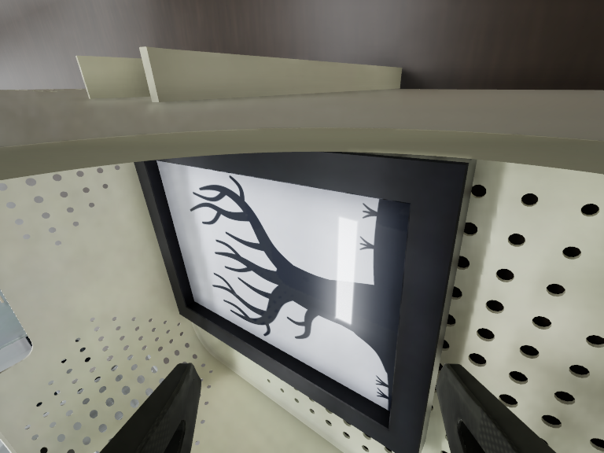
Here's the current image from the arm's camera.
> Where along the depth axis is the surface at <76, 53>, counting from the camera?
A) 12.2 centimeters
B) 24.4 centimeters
B
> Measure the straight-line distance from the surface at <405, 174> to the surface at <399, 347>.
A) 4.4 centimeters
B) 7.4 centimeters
B
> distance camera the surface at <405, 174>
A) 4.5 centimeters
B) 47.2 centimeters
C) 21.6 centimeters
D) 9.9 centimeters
D
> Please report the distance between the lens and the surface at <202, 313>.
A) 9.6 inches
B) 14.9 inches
A
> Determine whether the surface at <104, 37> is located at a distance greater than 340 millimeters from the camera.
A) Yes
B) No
B
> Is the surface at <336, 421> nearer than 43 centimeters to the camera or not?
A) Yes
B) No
A
